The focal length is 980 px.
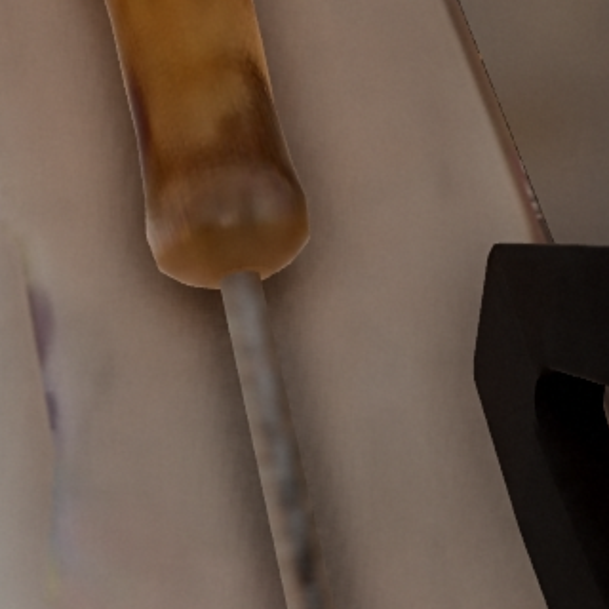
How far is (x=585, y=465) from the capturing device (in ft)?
0.273

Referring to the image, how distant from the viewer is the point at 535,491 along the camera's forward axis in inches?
3.38

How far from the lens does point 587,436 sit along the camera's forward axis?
0.085 metres

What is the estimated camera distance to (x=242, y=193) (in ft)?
0.356

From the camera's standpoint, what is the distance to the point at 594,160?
0.139m

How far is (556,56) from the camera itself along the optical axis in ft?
0.472

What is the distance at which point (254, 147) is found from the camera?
11.2 cm
